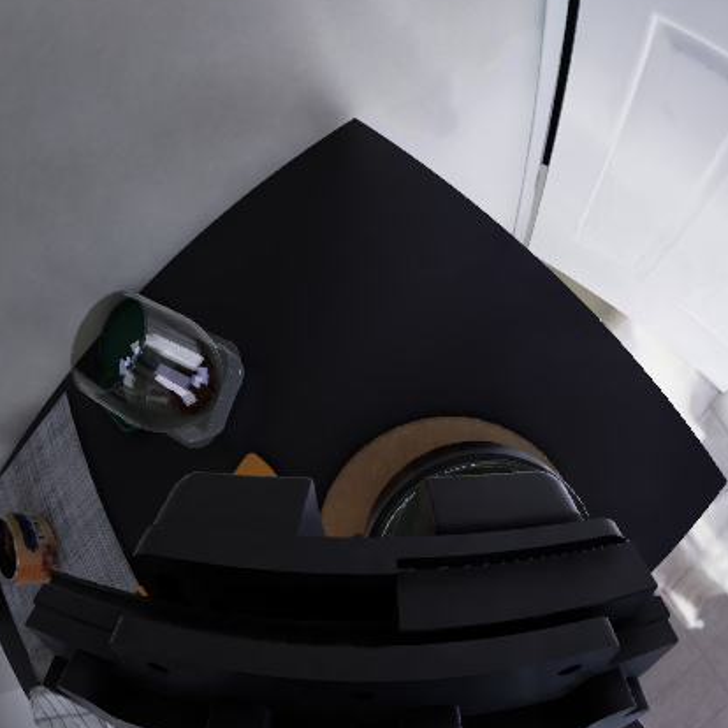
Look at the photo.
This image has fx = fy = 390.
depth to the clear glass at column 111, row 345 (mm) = 251
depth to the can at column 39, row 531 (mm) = 305
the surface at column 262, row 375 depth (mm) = 312
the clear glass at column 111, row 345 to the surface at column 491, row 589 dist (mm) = 298
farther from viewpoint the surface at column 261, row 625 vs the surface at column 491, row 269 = surface at column 491, row 269
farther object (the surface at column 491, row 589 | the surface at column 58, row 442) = surface at column 58, row 442
